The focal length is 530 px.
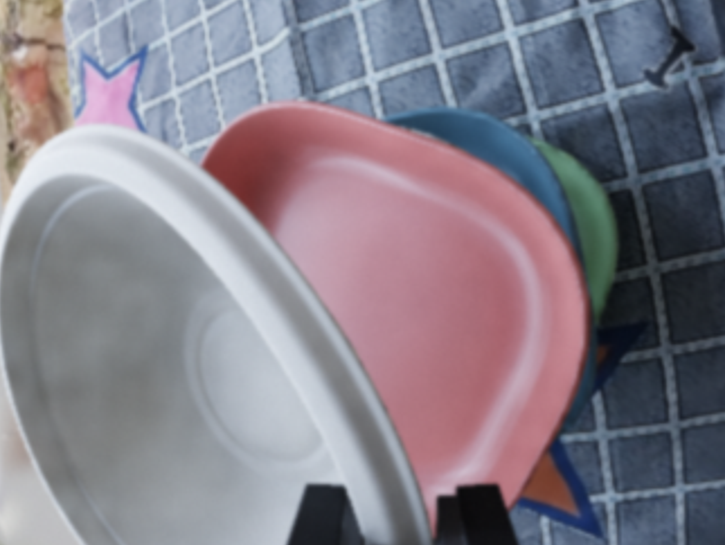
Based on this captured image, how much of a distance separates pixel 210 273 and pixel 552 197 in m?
0.119

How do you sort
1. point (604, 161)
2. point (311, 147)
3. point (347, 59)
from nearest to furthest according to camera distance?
1. point (311, 147)
2. point (604, 161)
3. point (347, 59)

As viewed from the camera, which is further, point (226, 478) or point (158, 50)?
point (158, 50)

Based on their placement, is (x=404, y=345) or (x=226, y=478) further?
(x=404, y=345)

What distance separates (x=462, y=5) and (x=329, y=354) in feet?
0.769

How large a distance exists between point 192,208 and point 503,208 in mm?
101

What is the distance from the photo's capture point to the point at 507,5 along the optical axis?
22.9 cm

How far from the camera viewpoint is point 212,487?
0.150 m

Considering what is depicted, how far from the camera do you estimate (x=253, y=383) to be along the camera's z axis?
13.8cm

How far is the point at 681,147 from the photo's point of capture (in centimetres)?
20.7

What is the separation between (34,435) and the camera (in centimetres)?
13.5

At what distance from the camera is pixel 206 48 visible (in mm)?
330

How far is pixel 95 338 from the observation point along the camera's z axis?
14.4 centimetres

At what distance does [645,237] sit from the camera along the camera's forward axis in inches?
8.88

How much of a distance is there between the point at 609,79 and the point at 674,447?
19.6 cm

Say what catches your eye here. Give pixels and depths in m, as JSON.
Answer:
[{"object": "white bowl", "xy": [140, 327], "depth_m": 0.149}]

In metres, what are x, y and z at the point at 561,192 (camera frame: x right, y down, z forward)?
(0.067, -0.026, 0.167)

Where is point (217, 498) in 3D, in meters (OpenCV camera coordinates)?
(-0.044, 0.070, 0.148)
